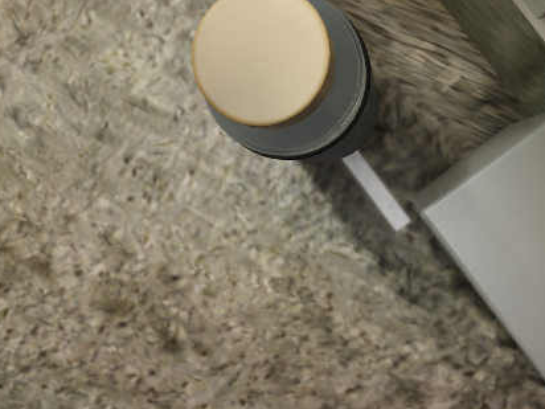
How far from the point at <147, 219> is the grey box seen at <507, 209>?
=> 0.263 m
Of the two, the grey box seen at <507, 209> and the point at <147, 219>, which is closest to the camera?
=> the grey box seen at <507, 209>
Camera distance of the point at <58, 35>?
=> 0.486 m
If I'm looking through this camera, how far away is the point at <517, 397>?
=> 0.446 m
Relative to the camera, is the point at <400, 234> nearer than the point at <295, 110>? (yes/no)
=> no
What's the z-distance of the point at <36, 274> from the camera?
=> 0.499 m
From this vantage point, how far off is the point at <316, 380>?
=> 0.468 m
